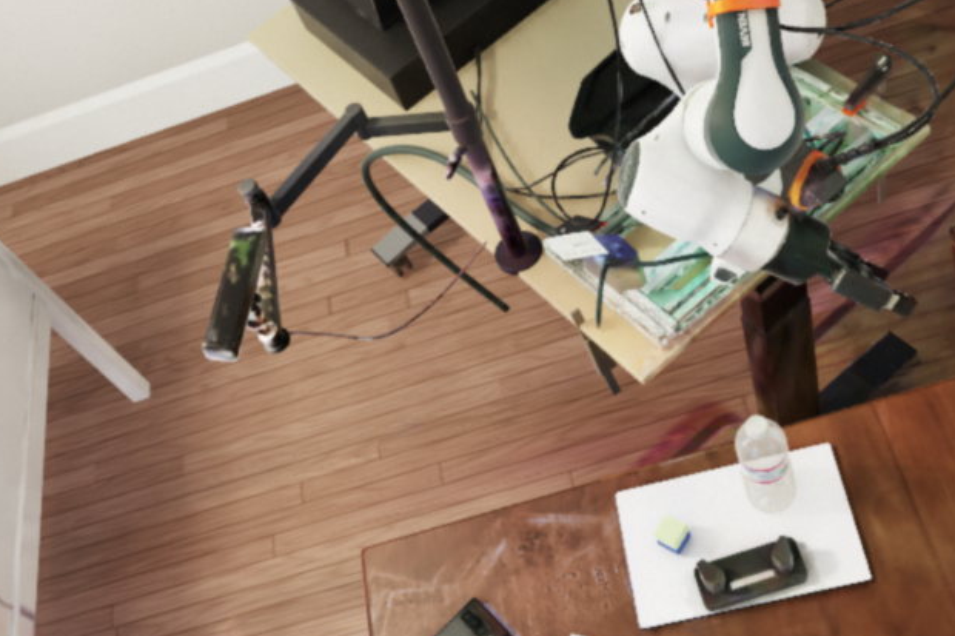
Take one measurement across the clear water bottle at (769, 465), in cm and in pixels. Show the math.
Actual size ~ 6.3 cm
Edges: (741, 471), (791, 461)
Apparent size = sqrt((791 - 741)**2 + (471 - 461)**2) = 51 px
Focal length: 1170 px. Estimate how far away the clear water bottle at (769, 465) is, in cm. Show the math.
Depth = focal length * actual size / apparent size = 1170 * 6.3 / 51 = 144.5 cm
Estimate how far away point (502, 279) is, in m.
2.869
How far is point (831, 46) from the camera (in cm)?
297.9
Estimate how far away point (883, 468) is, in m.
1.539
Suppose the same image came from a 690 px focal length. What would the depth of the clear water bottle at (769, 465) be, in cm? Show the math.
Depth = focal length * actual size / apparent size = 690 * 6.3 / 51 = 85.2 cm
